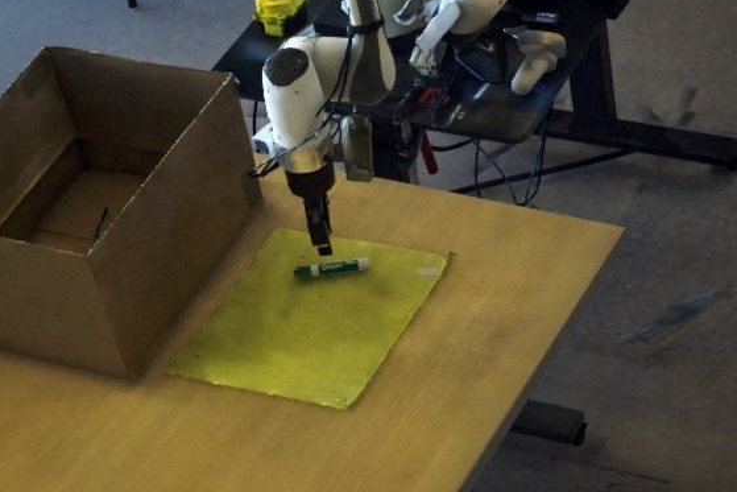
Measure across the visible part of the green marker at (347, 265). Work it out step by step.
Physical span ≈ 9.1 cm
Edge pixels: (311, 271), (369, 263)
Span in pixels = √((369 − 311)² + (271 − 263)²) = 59 px
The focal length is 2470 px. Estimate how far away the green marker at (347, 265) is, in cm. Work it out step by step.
Depth = focal length × physical span ÷ span in pixels = 2470 × 9.1 ÷ 59 = 381.0 cm
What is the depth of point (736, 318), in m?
4.726
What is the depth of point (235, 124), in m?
3.927
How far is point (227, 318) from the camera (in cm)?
383.7
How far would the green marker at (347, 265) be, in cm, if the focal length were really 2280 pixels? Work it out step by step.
Depth = focal length × physical span ÷ span in pixels = 2280 × 9.1 ÷ 59 = 351.7 cm
